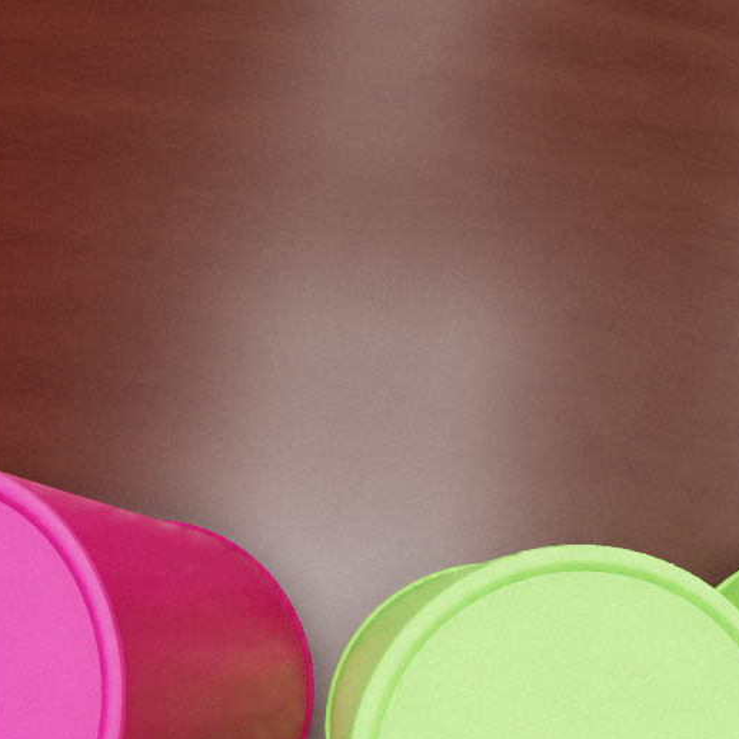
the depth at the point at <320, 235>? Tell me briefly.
Approximately 18.1 cm.

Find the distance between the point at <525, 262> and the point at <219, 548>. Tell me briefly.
8.3 cm

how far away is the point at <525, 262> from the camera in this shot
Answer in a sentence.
I'd say 17.8 cm.

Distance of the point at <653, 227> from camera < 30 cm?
yes

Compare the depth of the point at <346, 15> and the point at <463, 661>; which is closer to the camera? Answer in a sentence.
The point at <463, 661> is closest.

